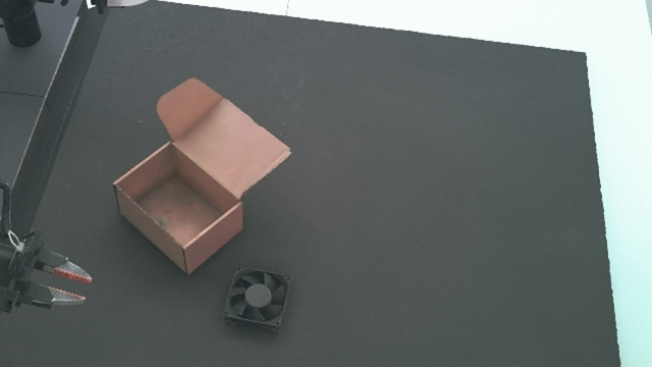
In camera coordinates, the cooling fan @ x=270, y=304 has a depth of 1.31 m.
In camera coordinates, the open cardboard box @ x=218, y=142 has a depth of 1.38 m.
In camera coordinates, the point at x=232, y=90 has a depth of 1.57 m.
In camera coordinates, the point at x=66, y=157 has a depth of 1.45 m.
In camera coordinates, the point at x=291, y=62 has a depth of 1.63 m.
